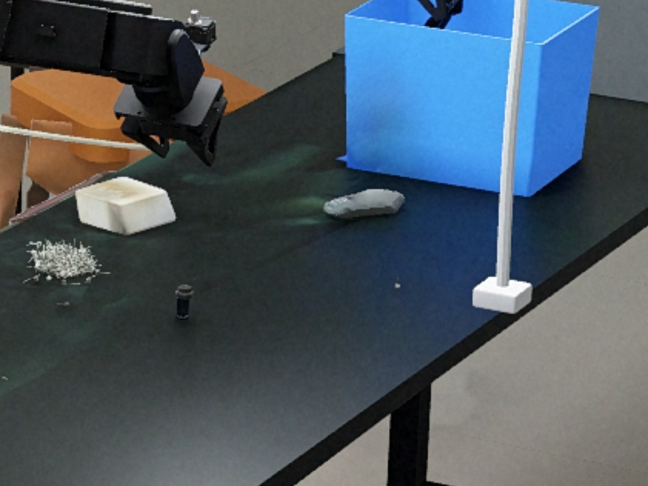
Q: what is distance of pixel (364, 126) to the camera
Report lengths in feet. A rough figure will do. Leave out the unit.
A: 16
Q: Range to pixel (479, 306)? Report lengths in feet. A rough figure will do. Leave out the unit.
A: 14
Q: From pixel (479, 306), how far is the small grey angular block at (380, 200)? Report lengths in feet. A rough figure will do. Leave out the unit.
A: 1
